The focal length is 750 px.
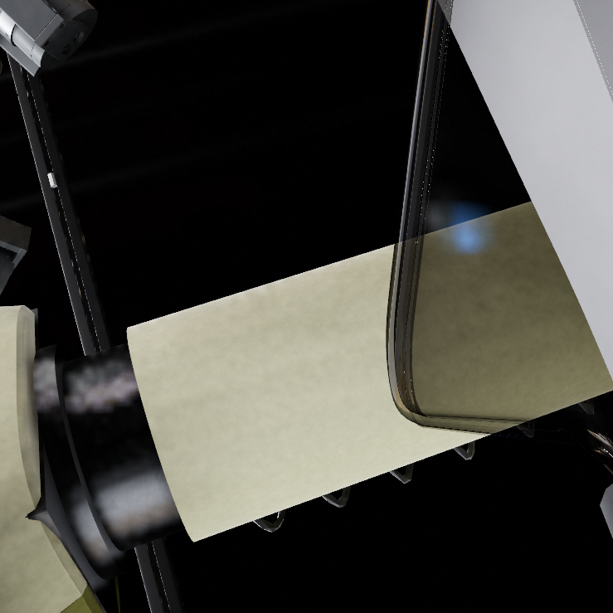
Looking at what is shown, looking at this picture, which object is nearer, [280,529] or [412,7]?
[280,529]

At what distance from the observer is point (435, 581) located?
1305mm

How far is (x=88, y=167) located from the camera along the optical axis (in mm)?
1586

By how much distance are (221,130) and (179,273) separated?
1.184 feet

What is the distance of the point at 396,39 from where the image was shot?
1744 millimetres

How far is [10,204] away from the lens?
5.007 ft

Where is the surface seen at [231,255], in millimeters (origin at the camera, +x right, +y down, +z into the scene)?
(-151, -103, 1494)

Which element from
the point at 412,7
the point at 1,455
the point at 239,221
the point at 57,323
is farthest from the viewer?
the point at 412,7

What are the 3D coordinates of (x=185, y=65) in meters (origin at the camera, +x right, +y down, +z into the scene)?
(-0.274, -0.545, 1.692)

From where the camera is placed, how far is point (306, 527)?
52.71 inches

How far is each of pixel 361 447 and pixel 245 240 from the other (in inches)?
41.71

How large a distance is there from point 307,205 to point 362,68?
15.27 inches

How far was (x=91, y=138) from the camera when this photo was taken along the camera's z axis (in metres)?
1.598

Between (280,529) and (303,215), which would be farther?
(303,215)

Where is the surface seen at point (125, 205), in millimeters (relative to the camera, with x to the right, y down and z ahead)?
(-366, -205, 1513)

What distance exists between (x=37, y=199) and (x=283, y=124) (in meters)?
0.540

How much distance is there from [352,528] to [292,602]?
163 millimetres

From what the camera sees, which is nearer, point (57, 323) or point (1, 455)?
point (1, 455)

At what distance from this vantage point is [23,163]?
1571mm

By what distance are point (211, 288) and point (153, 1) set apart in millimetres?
783

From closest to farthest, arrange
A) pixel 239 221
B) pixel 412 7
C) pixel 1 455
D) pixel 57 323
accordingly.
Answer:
pixel 1 455
pixel 57 323
pixel 239 221
pixel 412 7

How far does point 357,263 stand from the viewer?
0.525 metres

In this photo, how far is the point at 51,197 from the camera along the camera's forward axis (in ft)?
3.885
